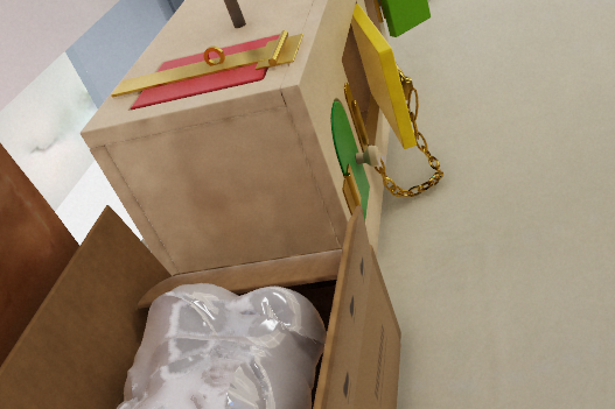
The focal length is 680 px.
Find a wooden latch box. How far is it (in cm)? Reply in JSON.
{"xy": [261, 48], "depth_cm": 35.1}
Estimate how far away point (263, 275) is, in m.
0.296
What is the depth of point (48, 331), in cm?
26.0
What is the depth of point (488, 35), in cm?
62.8
